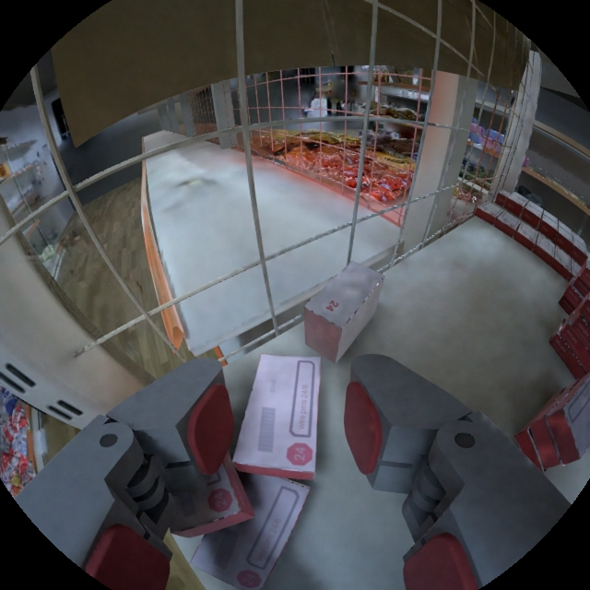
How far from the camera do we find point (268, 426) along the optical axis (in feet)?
0.320

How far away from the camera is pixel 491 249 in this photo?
0.737ft

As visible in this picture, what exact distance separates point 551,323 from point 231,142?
3.120ft

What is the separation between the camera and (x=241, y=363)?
0.490ft

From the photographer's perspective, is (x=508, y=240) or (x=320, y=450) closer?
(x=320, y=450)

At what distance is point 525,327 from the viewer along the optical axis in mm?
145

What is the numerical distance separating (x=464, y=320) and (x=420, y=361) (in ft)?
0.200

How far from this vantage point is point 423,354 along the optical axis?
5.66 inches

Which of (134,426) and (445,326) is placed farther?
(445,326)

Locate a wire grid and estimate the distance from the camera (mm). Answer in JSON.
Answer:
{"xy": [76, 200], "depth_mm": 48}

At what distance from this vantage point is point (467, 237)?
0.793 ft

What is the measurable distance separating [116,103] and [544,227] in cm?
55.3

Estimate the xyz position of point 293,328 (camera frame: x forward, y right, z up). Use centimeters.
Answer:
(16.7, -0.1, -2.4)

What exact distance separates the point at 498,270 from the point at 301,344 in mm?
233

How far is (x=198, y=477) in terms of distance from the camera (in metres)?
0.060

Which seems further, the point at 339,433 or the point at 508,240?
the point at 508,240

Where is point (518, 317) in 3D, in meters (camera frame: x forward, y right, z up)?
(0.153, 0.208, -0.021)

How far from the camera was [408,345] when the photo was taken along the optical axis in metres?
0.150
